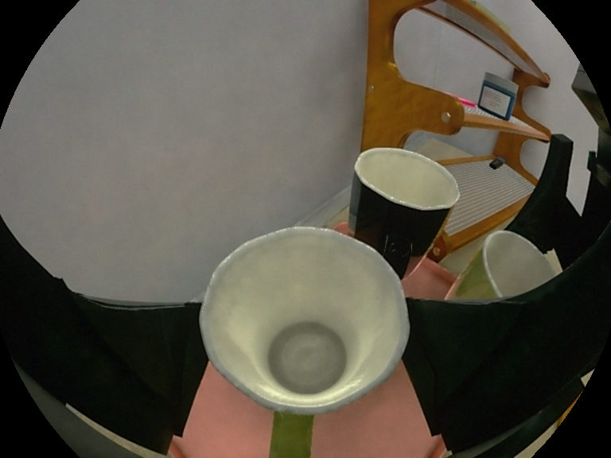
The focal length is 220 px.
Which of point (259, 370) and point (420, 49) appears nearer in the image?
point (259, 370)

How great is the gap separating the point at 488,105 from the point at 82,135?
1.563 ft

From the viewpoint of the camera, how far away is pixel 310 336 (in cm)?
16.7

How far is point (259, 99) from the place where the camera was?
16.6 cm

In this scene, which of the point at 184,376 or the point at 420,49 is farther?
the point at 420,49

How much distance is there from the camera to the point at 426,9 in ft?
0.507

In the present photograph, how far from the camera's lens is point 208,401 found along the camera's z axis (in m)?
0.129

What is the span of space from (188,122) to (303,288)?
5.67 inches

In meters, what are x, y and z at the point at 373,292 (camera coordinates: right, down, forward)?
(0.035, 0.033, 0.107)

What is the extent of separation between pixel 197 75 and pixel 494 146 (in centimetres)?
71.2

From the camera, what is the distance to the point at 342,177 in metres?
0.339

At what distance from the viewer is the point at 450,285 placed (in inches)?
7.95

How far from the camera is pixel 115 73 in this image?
0.074m

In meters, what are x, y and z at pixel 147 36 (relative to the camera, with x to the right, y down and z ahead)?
(-0.098, -0.119, 0.074)

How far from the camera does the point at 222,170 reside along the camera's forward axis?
0.178 metres

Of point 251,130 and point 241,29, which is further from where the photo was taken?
point 251,130

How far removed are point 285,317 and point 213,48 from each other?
0.208m
